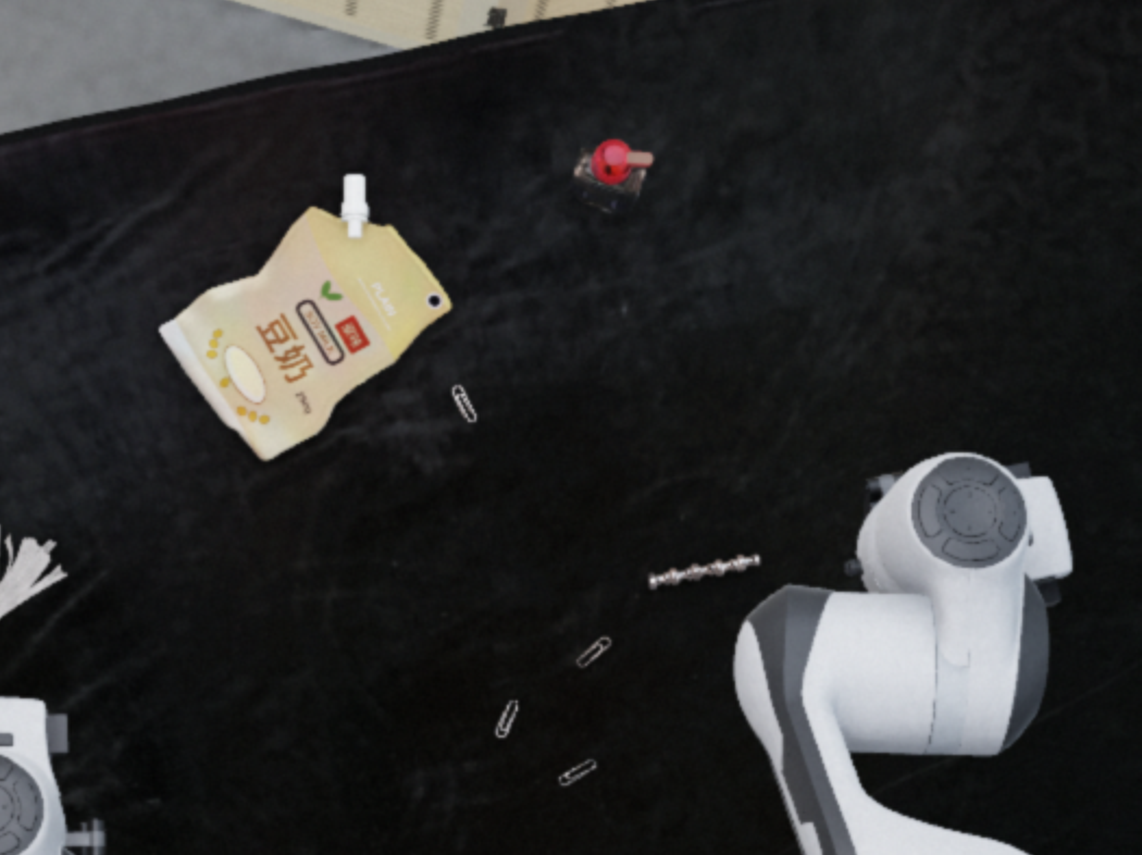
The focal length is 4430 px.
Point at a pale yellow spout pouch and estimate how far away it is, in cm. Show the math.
Position in the image: (307, 312)
Edges: (209, 403), (407, 246)
Size in the image = √((407 − 209)² + (403 − 246)²) = 253 px
True size ≈ 18.7 cm
Distance from the camera = focal length × true size / size in the image = 4430 × 18.7 / 253 = 327.4 cm
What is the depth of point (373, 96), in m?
3.250
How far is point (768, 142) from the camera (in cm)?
324.8
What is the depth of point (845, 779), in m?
2.566
